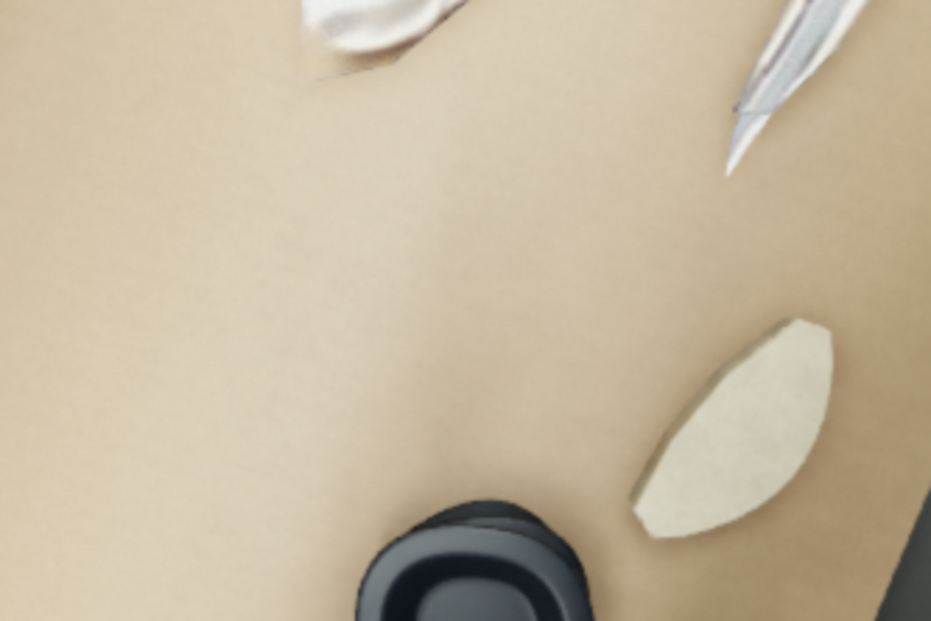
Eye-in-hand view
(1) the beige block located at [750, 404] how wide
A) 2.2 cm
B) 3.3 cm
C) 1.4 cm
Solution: B
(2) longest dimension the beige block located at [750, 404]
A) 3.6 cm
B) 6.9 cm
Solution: B
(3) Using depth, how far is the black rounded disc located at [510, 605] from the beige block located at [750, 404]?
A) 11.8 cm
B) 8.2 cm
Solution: B
